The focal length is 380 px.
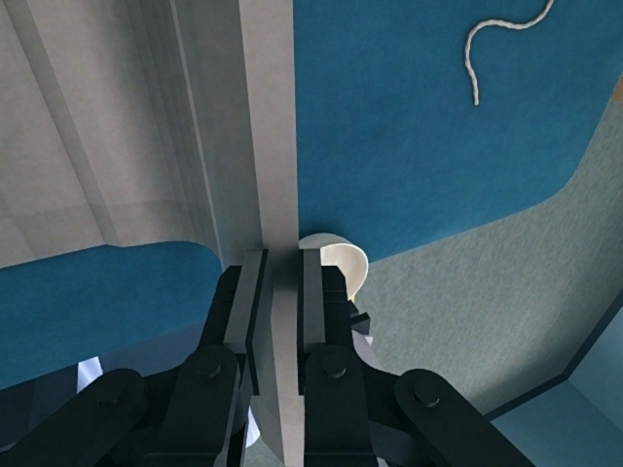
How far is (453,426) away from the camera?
0.228ft

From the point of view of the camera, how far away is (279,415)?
0.18 m

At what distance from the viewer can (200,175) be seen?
1.018ft

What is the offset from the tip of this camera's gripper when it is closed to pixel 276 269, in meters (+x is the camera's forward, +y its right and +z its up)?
(0.006, -0.003, 0.004)

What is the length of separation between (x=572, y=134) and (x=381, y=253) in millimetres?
365

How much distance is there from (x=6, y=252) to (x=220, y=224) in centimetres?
31.5

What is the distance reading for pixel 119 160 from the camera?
0.32 meters

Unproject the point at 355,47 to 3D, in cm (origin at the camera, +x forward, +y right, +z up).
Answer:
(37.2, 4.4, 18.4)

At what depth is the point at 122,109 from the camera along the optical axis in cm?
29.8

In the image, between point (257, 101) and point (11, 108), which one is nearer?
point (257, 101)

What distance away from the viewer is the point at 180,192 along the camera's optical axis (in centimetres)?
34.3

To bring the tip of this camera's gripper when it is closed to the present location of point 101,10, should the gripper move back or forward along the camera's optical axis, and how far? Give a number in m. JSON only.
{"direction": "forward", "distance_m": 0.142}

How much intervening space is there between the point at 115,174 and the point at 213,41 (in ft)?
0.92

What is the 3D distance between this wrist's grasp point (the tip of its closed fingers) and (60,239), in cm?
33.0

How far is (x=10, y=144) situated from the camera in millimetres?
297

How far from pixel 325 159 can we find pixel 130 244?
226 millimetres

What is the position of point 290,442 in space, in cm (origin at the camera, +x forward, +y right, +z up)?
(19.5, -1.1, -10.8)

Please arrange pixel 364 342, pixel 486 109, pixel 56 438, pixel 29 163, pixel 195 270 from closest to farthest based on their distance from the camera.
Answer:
pixel 56 438
pixel 29 163
pixel 195 270
pixel 486 109
pixel 364 342

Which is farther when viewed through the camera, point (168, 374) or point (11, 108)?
point (11, 108)

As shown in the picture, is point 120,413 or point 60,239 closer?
point 120,413

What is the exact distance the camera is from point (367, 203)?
0.50m

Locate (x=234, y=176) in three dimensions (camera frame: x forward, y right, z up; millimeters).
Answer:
(111, -23, 17)

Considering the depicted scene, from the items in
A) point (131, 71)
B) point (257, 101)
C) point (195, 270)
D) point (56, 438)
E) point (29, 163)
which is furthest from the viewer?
point (195, 270)

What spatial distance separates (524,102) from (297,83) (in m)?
0.34

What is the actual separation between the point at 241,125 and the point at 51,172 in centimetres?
30.3

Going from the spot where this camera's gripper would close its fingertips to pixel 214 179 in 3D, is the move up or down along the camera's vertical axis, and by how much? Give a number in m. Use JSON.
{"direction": "up", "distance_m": 0.034}

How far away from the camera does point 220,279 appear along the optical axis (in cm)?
10.8
